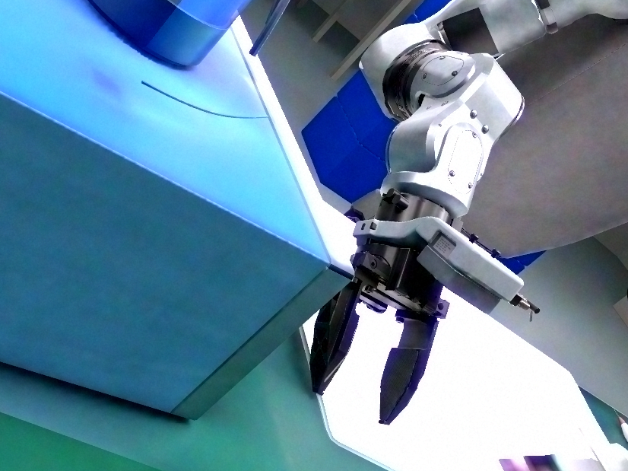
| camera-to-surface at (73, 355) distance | 13in |
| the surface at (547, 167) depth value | 30in |
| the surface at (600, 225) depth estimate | 33in |
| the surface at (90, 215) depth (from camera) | 11in |
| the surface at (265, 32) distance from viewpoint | 16in |
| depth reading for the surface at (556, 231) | 33in |
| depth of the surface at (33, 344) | 13in |
